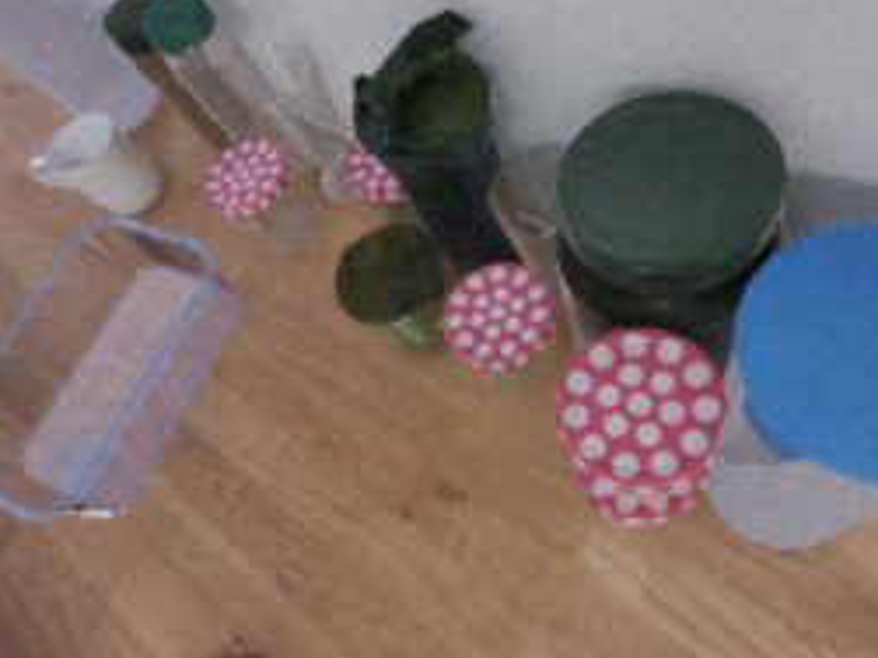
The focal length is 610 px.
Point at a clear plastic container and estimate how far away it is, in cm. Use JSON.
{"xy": [131, 313], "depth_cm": 66.0}
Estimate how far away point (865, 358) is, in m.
0.235
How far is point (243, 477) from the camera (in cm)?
55.5
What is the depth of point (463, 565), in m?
0.482
